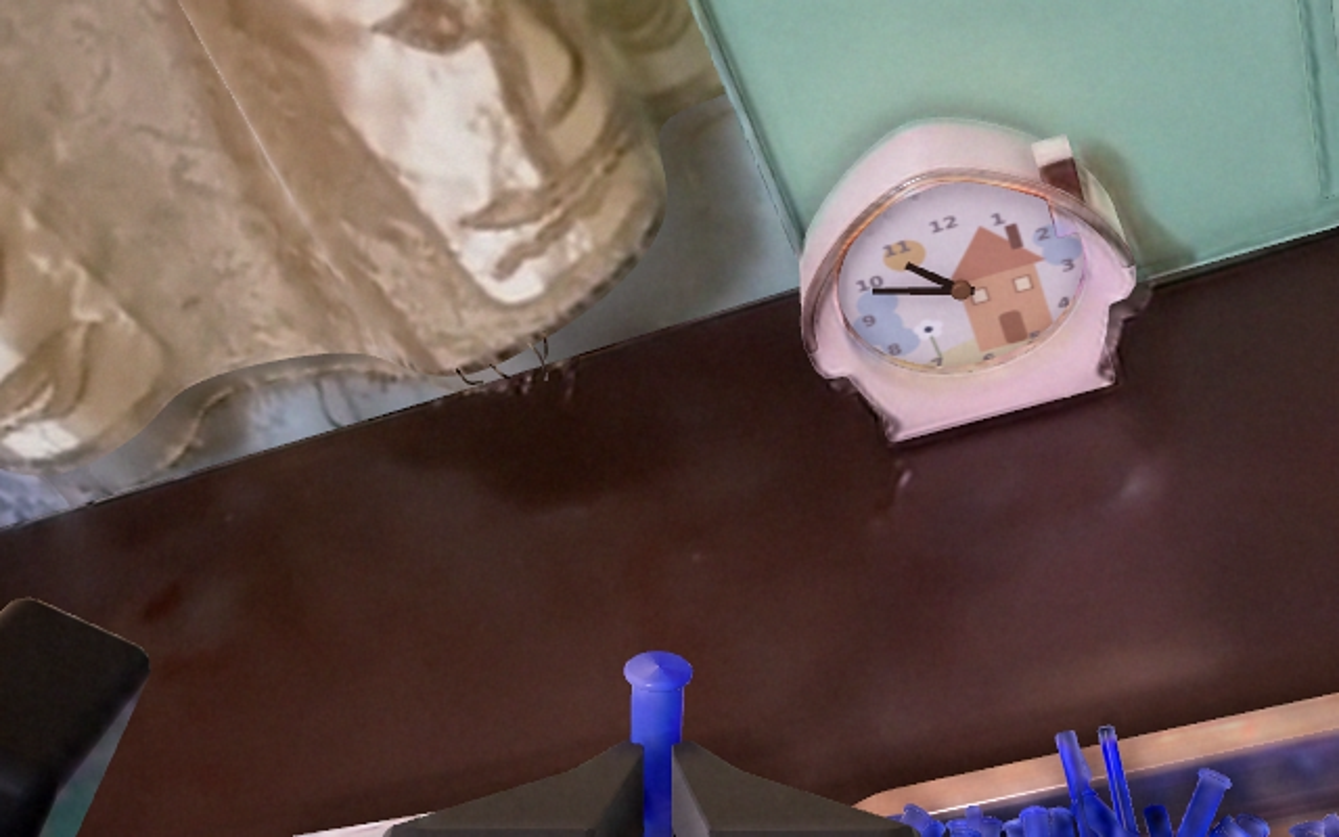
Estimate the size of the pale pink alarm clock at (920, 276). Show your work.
Real span ≈ 11.0 cm
Endpoints: (801, 308), (1121, 224)
Span in pixels = √((1121 - 801)² + (308 - 224)²) = 331 px
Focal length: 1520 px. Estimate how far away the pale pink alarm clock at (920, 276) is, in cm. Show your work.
Depth = focal length · real span / span in pixels = 1520 · 11.0 / 331 = 50.5 cm
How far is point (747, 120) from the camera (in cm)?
53.1
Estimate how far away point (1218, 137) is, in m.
0.539
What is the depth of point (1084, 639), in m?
0.483
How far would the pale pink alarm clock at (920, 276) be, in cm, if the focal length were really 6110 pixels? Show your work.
Depth = focal length · real span / span in pixels = 6110 · 11.0 / 331 = 203.1 cm
